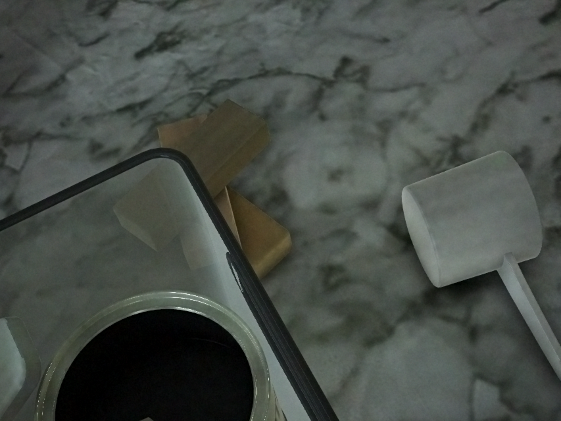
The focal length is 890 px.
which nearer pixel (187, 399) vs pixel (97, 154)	Pixel (187, 399).
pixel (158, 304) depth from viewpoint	33.1 cm.
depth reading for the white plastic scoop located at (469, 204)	36.5 cm.
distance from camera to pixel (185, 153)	39.9 cm.
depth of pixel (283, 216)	42.9 cm.
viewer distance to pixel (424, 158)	43.7 cm.
